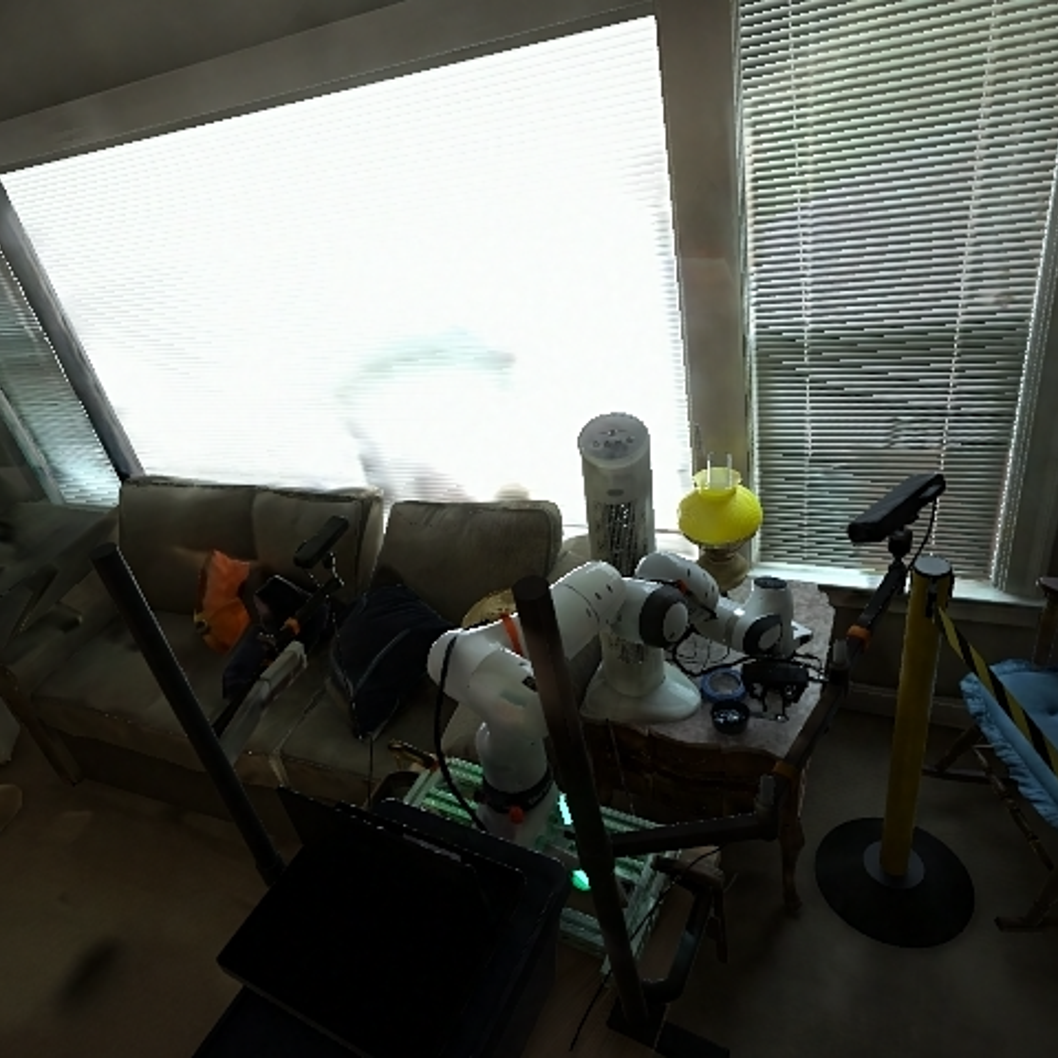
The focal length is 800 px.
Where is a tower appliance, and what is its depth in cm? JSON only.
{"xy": [624, 508], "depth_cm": 161.2}
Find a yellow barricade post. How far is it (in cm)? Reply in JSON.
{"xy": [865, 882], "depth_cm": 199.7}
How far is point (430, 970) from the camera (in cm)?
104.7
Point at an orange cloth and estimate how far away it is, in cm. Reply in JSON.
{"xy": [232, 576], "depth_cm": 254.4}
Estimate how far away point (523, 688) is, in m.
1.16
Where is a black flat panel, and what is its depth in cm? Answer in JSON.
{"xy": [331, 951], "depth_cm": 110.1}
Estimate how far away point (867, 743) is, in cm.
240.5
